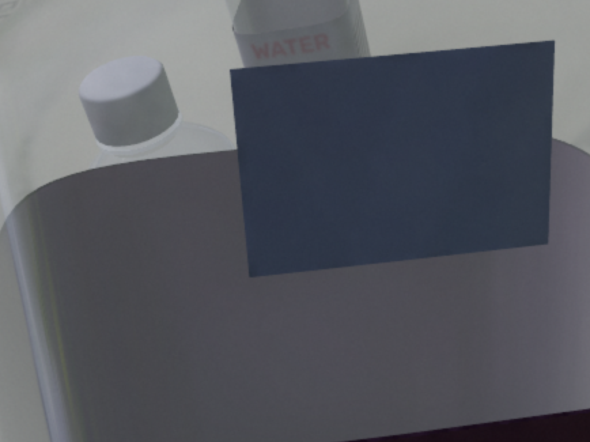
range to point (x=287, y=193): 0.05 metres
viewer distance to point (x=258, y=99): 0.05 metres
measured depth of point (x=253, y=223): 0.05 metres
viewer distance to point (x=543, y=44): 0.05 metres
